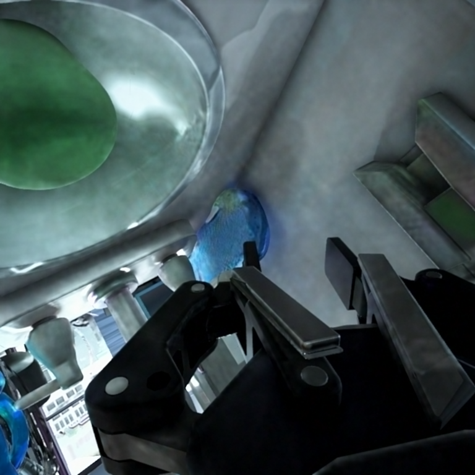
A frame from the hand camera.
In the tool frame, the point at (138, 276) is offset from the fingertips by 4 inches to the left, 2 inches down and 3 inches forward.
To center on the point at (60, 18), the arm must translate left.
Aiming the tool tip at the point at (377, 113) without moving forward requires 2 inches to the right and 3 inches up.
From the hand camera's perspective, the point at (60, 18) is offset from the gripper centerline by 4 inches up.
